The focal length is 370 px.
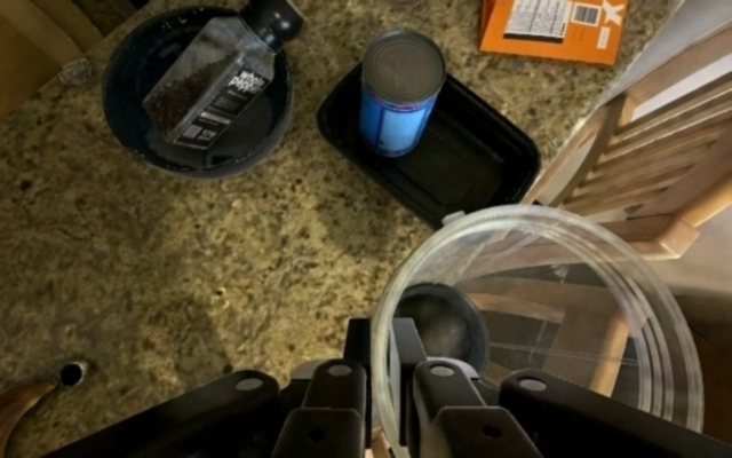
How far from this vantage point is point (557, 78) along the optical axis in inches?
18.02

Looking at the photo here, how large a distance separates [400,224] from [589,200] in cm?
39.8

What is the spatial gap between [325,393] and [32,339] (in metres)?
0.440

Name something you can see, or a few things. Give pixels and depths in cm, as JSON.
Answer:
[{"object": "pepper jar", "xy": [213, 83], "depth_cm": 33.5}, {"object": "blue can", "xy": [387, 127], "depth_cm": 35.6}]

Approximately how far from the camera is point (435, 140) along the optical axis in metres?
0.427

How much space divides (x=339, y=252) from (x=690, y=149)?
1.558ft

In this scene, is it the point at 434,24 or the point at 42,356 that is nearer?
the point at 42,356

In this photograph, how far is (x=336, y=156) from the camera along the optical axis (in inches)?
16.59

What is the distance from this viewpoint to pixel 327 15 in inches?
18.13

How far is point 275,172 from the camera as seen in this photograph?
16.28 inches

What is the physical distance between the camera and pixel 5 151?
403 mm

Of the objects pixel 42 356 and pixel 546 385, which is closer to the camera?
pixel 546 385

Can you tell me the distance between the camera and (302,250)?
1.301 feet

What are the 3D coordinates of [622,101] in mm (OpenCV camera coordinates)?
(511, -254, 739)

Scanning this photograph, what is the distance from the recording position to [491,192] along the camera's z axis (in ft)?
1.373

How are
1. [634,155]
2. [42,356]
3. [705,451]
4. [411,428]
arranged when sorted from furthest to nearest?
1. [634,155]
2. [42,356]
3. [411,428]
4. [705,451]

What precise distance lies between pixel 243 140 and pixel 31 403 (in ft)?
1.041

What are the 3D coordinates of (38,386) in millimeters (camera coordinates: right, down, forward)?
(-305, 146, 345)
